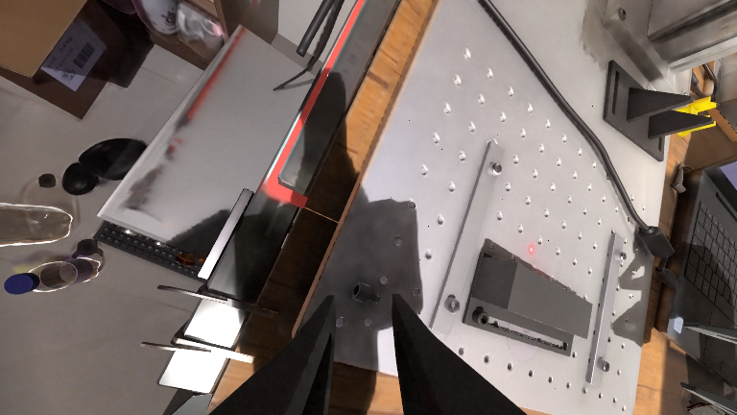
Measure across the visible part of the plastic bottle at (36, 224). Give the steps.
Real size ~ 9.3 cm
Endpoints: (36, 205), (36, 243)
Size in the image = 243 - 205 = 38 px
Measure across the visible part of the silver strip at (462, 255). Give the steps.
Real size ~ 14.1 cm
Endpoints: (438, 332), (497, 145)
Size in the image = sqrt((497 - 438)**2 + (332 - 145)**2) = 196 px
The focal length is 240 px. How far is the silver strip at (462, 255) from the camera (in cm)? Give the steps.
Depth = focal length * real size / size in the image = 240 * 14.1 / 196 = 17.3 cm
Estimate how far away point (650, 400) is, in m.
0.277
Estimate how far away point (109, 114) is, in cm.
72.1
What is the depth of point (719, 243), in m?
0.326
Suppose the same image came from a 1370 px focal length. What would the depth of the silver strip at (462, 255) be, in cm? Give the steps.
Depth = focal length * real size / size in the image = 1370 * 14.1 / 196 = 98.6 cm
